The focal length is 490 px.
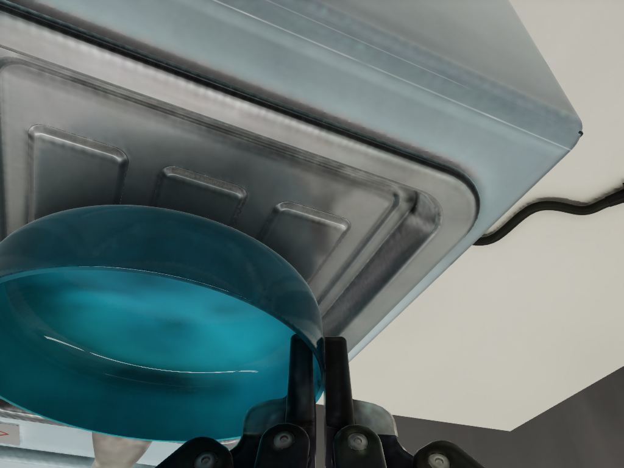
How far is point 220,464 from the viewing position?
0.110 meters

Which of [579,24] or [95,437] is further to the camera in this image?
[579,24]

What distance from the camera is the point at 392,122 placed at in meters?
0.118

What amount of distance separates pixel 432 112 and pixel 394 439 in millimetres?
82

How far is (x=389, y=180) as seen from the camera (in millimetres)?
127

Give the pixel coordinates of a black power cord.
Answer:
(612,198)

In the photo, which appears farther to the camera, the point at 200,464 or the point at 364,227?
the point at 364,227

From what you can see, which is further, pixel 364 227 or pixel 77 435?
pixel 77 435

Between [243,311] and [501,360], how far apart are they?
549mm

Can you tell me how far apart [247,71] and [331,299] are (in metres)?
0.101

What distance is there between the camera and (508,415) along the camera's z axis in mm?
766

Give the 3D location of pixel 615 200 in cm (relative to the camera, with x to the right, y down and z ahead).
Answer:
(25.1, -2.7, 40.2)

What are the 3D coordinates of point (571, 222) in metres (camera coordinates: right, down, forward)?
(0.234, -0.010, 0.438)

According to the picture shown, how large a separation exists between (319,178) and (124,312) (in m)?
0.088

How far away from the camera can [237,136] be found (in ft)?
0.429

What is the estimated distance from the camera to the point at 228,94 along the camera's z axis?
109 millimetres

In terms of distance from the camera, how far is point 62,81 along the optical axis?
11.9cm

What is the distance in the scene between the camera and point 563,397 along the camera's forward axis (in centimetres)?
71.4
